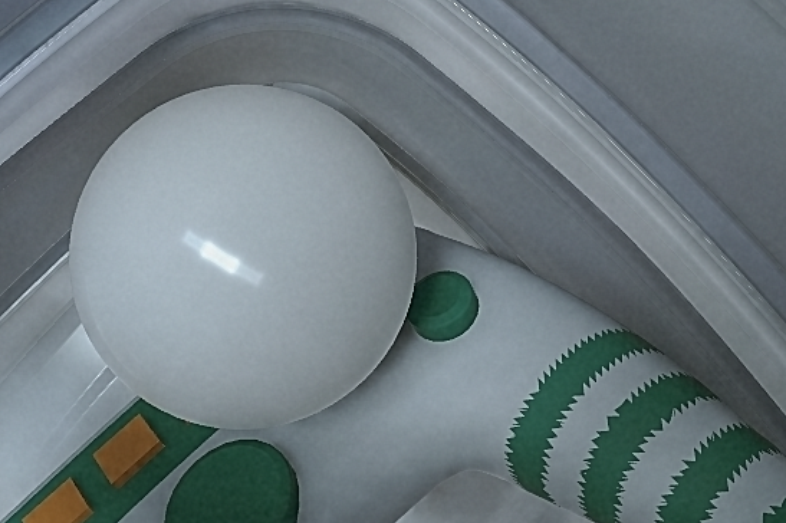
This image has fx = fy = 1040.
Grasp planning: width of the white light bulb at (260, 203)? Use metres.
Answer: 0.056 metres
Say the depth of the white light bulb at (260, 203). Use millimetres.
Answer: 157 millimetres
